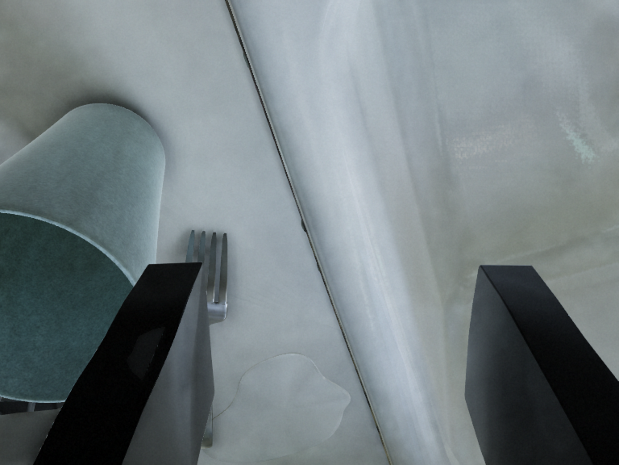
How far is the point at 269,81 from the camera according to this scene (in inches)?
11.51

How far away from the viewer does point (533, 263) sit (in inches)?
23.26

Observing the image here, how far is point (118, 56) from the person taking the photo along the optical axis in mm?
297

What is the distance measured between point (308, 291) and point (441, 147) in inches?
8.38

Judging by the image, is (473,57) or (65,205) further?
(473,57)

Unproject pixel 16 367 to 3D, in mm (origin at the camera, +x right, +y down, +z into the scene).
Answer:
(-117, 54, 248)

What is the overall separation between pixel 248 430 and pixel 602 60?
396mm

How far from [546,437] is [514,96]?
48.8cm

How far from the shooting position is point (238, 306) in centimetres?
38.4

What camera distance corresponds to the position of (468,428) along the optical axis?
0.494 meters

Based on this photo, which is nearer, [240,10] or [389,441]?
[240,10]

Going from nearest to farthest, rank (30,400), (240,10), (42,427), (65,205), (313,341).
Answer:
(42,427) < (65,205) < (30,400) < (240,10) < (313,341)

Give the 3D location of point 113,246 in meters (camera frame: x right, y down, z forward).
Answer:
(-0.065, 0.005, 0.207)

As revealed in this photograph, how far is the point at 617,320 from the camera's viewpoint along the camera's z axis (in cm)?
54.2

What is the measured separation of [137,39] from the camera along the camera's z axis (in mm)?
292

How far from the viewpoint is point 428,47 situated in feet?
1.569

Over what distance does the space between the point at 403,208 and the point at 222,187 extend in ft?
0.472
